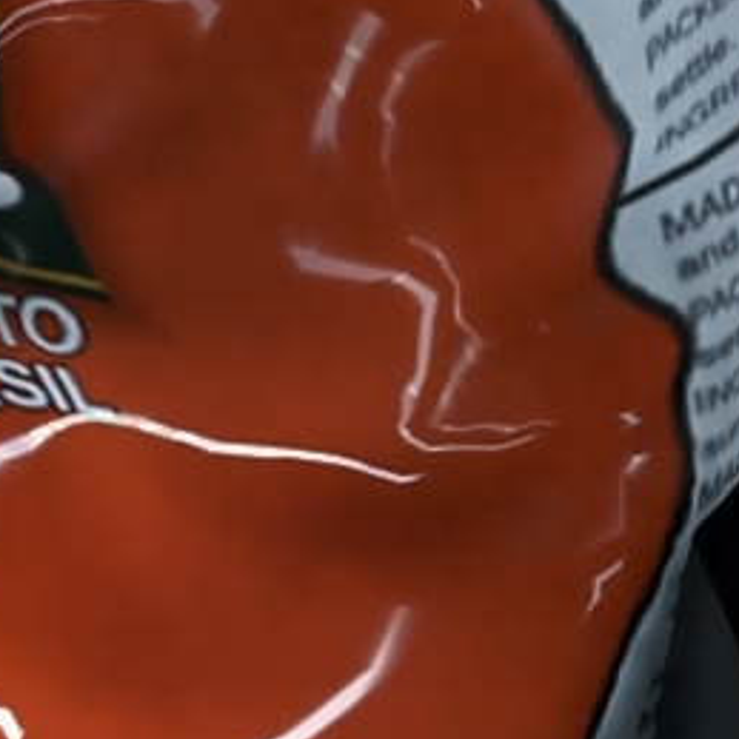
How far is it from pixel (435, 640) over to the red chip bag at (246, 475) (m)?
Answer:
Looks like 0.016m.
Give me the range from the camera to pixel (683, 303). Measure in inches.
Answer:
Estimated at 4.4in.
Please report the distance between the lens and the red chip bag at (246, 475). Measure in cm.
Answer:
Around 12.2cm.
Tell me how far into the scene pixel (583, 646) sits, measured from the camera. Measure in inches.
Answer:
That's 4.7in.
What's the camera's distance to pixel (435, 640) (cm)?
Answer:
11.8cm or so.
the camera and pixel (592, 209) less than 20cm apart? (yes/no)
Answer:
yes
